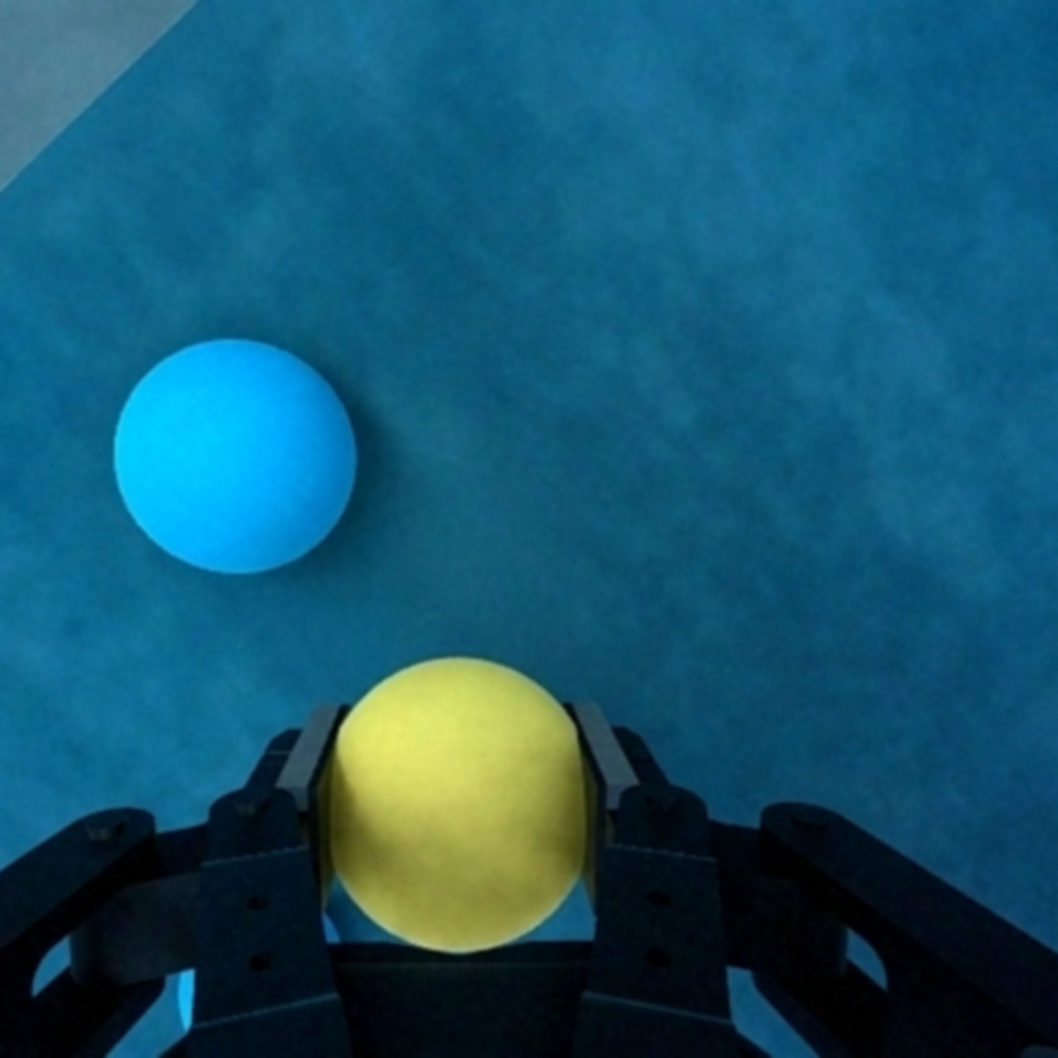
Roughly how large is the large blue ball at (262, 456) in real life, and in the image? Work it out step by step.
Physical span ≈ 6.0 cm
Edge pixels: (114, 456), (356, 456)
Span in pixels = 356 - 114 = 242 px
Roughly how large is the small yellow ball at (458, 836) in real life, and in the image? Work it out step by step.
Physical span ≈ 4.6 cm
Edge pixels: (458, 656), (458, 951)
Span in pixels = 951 - 656 = 295 px
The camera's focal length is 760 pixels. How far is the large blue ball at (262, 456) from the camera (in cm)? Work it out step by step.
Distance = focal length * physical span / span in pixels = 760 * 6.0 / 242 = 18.8 cm
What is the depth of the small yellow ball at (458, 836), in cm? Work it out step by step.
Distance = focal length * physical span / span in pixels = 760 * 4.6 / 295 = 11.9 cm
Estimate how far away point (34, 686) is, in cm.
25.1
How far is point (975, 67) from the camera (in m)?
0.22
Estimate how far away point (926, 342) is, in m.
0.23
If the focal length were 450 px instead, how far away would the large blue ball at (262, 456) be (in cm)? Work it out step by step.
Distance = focal length * physical span / span in pixels = 450 * 6.0 / 242 = 11.2 cm
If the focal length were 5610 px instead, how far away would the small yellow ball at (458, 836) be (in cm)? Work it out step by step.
Distance = focal length * physical span / span in pixels = 5610 * 4.6 / 295 = 87.5 cm
